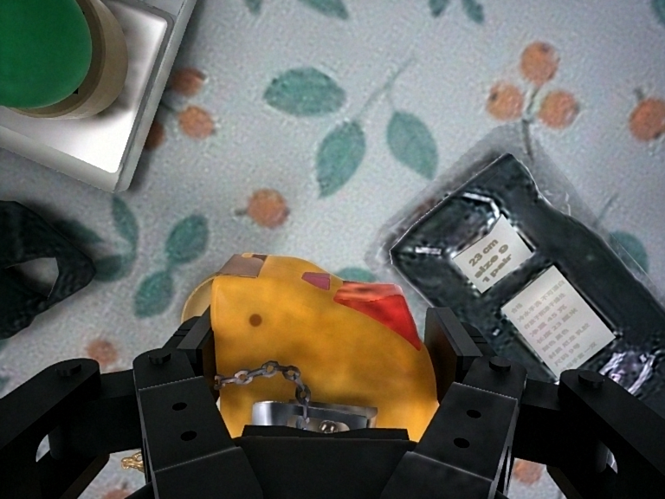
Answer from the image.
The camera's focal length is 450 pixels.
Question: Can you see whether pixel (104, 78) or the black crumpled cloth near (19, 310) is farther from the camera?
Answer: black crumpled cloth near (19, 310)

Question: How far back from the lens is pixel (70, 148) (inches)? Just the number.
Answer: 9.8

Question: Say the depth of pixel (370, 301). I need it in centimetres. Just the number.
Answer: 12.9

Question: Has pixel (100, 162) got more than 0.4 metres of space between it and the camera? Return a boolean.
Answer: False

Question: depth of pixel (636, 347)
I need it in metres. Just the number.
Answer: 0.268

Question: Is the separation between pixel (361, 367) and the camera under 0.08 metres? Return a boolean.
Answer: False

